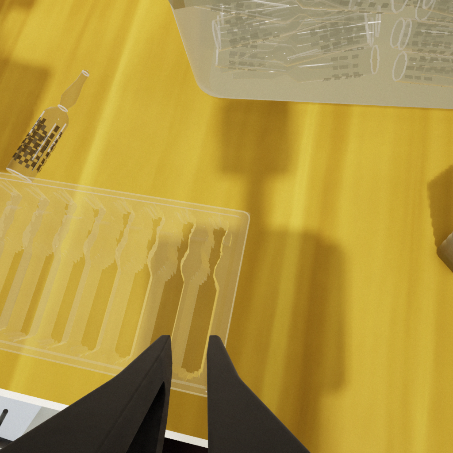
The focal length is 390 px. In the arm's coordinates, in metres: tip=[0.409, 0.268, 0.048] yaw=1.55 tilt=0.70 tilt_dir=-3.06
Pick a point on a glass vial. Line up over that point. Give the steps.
Glass vial: at (33, 152)
Going straight down, the gripper lands at: (214, 350)
Offset right in the picture ≈ -0.111 m
Offset up in the picture ≈ 0.114 m
Picture right, in the arm's axes = (cos(yaw), sin(yaw)) = (cos(1.55), sin(1.55)) = (0.021, 1.000)
Picture up, in the arm's axes = (-sin(yaw), cos(yaw)) = (-1.000, 0.021)
Move = offset right · picture right + offset up · picture up = -0.111 · (0.021, 1.000) + 0.114 · (-1.000, 0.021) = (-0.116, -0.109) m
Target = tip + move = (0.409, 0.268) + (-0.116, -0.109) = (0.293, 0.159) m
Distance to move = √((-0.116)² + (-0.109)²) = 0.159 m
Lined up before moving (within 0.02 m)? 0.159 ≥ 0.02, so no
